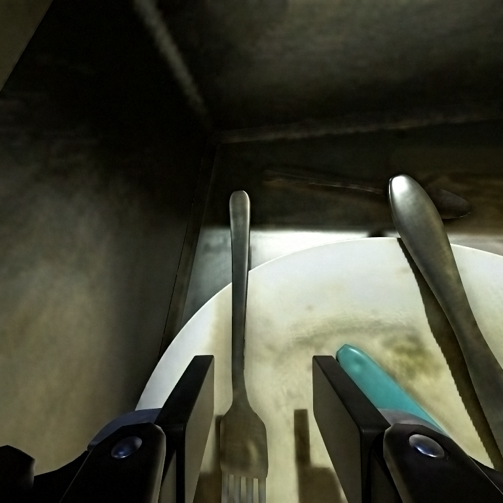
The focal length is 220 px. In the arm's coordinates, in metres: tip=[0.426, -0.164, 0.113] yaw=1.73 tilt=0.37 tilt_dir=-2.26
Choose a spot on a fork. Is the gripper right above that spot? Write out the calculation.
Fork: at (248, 452)
Spot straight below the gripper: (281, 360)
Error right in the picture ≈ -0.018 m
Error up in the picture ≈ -0.044 m
Picture right, in the arm's axes = (cos(yaw), sin(yaw)) = (cos(1.73), sin(1.73)) = (-0.159, 0.987)
Picture up, in the arm's axes = (-sin(yaw), cos(yaw)) = (-0.987, -0.159)
Move = error right * picture right + error up * picture up = -0.018 * (-0.159, 0.987) + (-0.044) * (-0.987, -0.159) = (0.046, -0.011) m
Target = tip + move = (0.426, -0.164) + (0.046, -0.011) = (0.472, -0.175) m
Length of the move = sqrt(0.046^2 + (-0.011)^2) = 0.047 m
Lined up (within 0.02 m)? 0.047 >= 0.02, so no
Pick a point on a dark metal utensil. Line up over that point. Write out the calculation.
Dark metal utensil: at (415, 217)
Spot straight below the gripper: (281, 360)
Error right in the picture ≈ 0.075 m
Error up in the picture ≈ 0.072 m
Picture right, in the arm's axes = (cos(yaw), sin(yaw)) = (cos(1.73), sin(1.73)) = (-0.159, 0.987)
Picture up, in the arm's axes = (-sin(yaw), cos(yaw)) = (-0.987, -0.159)
Move = error right * picture right + error up * picture up = 0.075 * (-0.159, 0.987) + 0.072 * (-0.987, -0.159) = (-0.083, 0.063) m
Target = tip + move = (0.426, -0.164) + (-0.083, 0.063) = (0.343, -0.101) m
Length of the move = sqrt((-0.083)^2 + 0.063^2) = 0.104 m
Lined up to begin with (within 0.02 m)? 0.104 >= 0.02, so no
